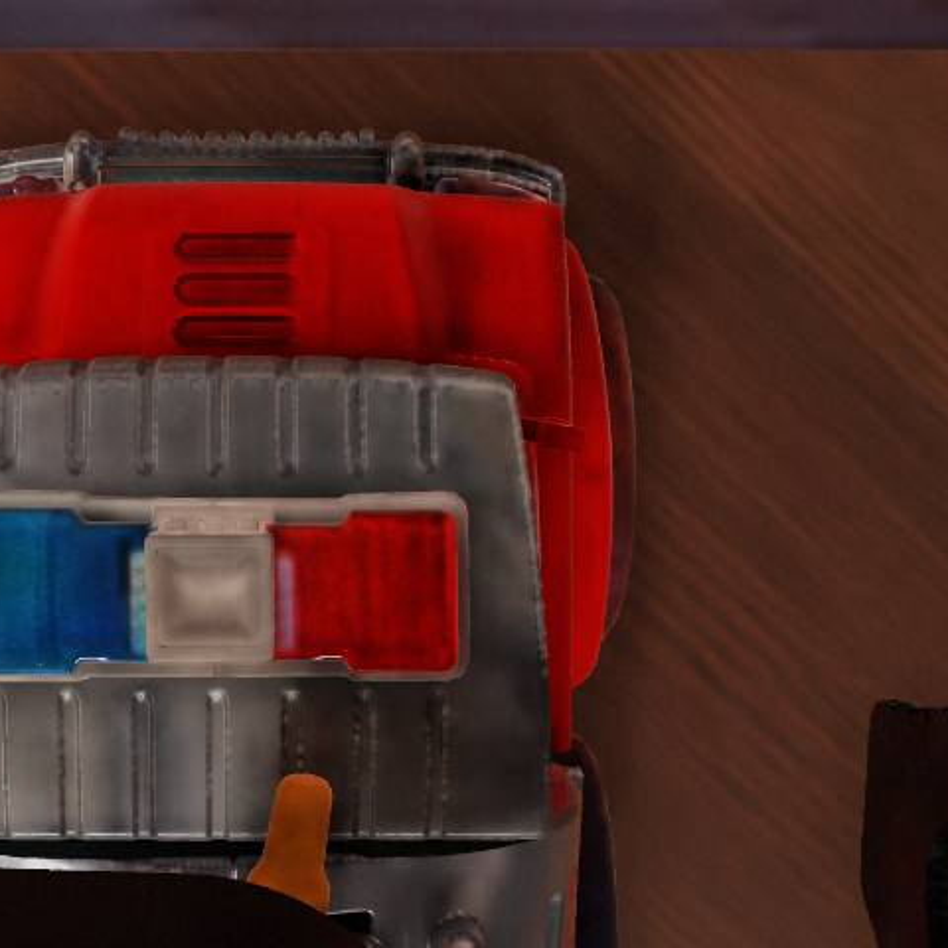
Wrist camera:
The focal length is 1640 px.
**Is the spot at (745, 929) rightward of where the gripper currently is?**
Yes.

**Find the left/right offset of the spot at (524, 299) relative to the tips of the gripper. Reply in plain English.**
For the fingers to line up with the spot at (524, 299), the hand should shift 16 mm to the right.

**You're looking through the wrist camera. How would you move to aim straight at the spot at (324, 76)? Reply in plain English.**
Lining up the fingers on the spot at (324, 76) means moving them 0 mm to the right and 51 mm up.

**How far is the spot at (324, 76) in front of your fingers, counting only the direction they point? Reply in plain English.**
The fingertips would draw level with the spot at (324, 76) after a forward move of 57 mm.

